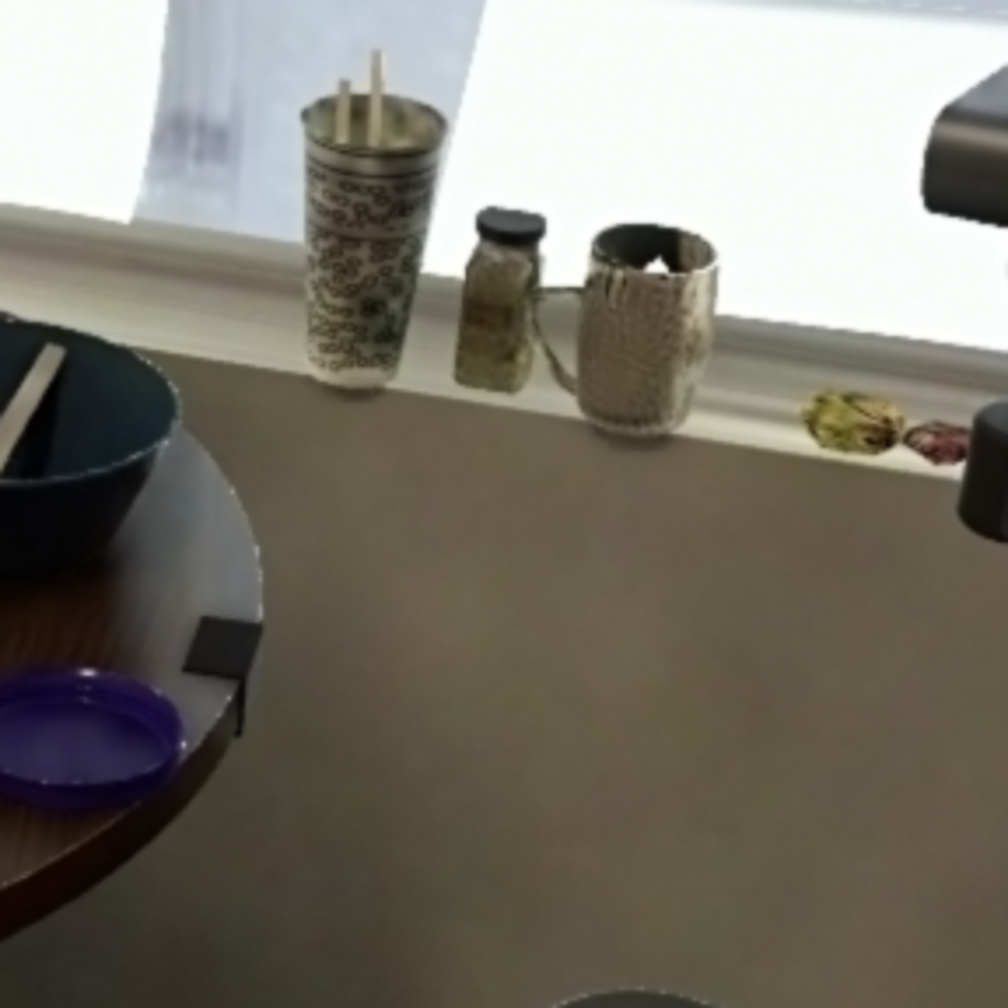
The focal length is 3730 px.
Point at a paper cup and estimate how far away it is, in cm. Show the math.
Position in the image: (383, 260)
Endpoints: (304, 239), (427, 239)
Span in pixels = 427 - 304 = 123 px
True span ~ 7.4 cm
Distance from the camera = focal length * true span / span in pixels = 3730 * 7.4 / 123 = 224.4 cm
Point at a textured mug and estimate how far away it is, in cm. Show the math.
Position in the image: (628, 393)
Endpoints: (604, 426), (626, 224)
Span in pixels = sqrt((626 - 604)**2 + (426 - 224)**2) = 203 px
True span ~ 12.4 cm
Distance from the camera = focal length * true span / span in pixels = 3730 * 12.4 / 203 = 227.8 cm
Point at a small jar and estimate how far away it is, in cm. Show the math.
Position in the image: (484, 337)
Endpoints: (489, 391), (512, 210)
Span in pixels = sqrt((512 - 489)**2 + (391 - 210)**2) = 182 px
True span ~ 11.2 cm
Distance from the camera = focal length * true span / span in pixels = 3730 * 11.2 / 182 = 229.5 cm
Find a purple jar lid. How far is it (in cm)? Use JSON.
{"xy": [89, 719], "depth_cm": 153.2}
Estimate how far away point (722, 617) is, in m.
2.351
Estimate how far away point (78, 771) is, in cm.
149.5
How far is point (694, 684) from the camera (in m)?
2.379
